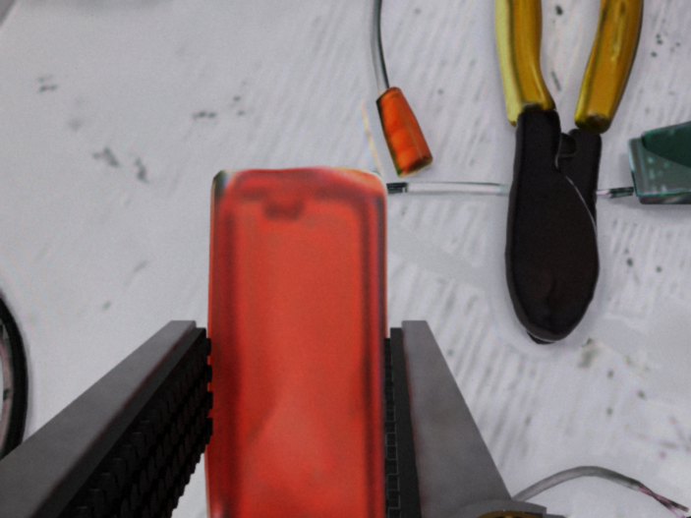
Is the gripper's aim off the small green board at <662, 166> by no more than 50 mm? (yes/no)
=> No.
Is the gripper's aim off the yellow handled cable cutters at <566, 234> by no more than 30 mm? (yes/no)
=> No.
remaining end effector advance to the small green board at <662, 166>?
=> ~115 mm.
